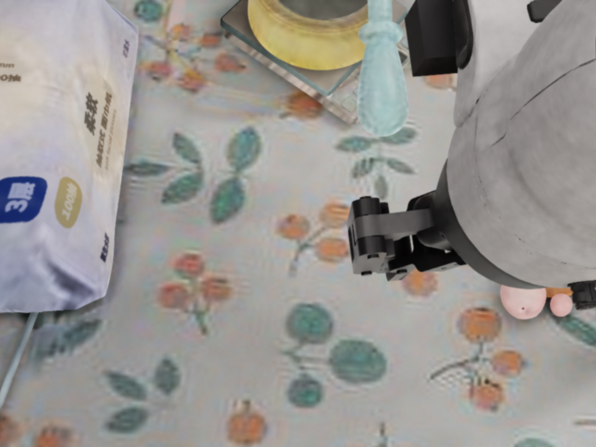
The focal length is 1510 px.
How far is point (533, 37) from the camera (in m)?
0.486
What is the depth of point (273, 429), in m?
0.935
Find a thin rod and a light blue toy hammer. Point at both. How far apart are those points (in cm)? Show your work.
Thin rod: pixel (5, 384), depth ≈ 93.2 cm
Light blue toy hammer: pixel (383, 64), depth ≈ 89.3 cm
Gap in the image plane ≈ 30.2 cm
Depth gap = 93.2 - 89.3 = 3.9 cm
Total distance = sqrt(gap in the image plane^2 + depth gap^2) = sqrt(30.2^2 + 3.9^2) = 30.5 cm
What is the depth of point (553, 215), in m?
0.502
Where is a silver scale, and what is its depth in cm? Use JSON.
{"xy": [329, 87], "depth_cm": 104.5}
